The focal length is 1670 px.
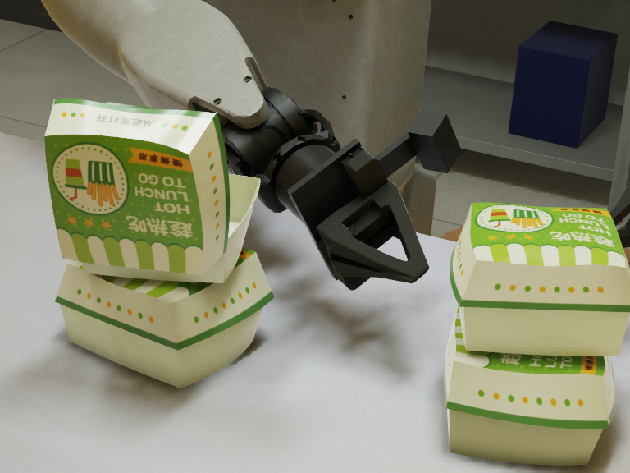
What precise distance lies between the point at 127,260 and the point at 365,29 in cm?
43.1

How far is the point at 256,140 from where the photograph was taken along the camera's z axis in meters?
1.321

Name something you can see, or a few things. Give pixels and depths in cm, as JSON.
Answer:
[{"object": "green white burger box", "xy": [121, 191], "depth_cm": 110.4}]

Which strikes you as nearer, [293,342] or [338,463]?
[338,463]

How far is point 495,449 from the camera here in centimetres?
114.5

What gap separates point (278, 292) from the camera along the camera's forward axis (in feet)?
4.471

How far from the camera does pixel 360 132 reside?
1524 mm

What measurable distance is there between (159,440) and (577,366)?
289 mm

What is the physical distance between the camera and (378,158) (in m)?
1.277

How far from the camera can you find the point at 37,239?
1.423 metres

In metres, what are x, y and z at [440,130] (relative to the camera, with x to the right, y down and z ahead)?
(0.096, -0.080, 1.264)

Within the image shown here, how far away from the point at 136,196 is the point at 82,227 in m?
0.053

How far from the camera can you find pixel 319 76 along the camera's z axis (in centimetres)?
152.0

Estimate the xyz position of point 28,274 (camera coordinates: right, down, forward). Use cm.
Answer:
(-23.3, 3.1, 136.1)

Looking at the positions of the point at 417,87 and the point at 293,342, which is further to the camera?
the point at 417,87

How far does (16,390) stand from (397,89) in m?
0.540

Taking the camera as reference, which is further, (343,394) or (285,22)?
(285,22)

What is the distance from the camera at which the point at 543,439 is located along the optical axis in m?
1.135
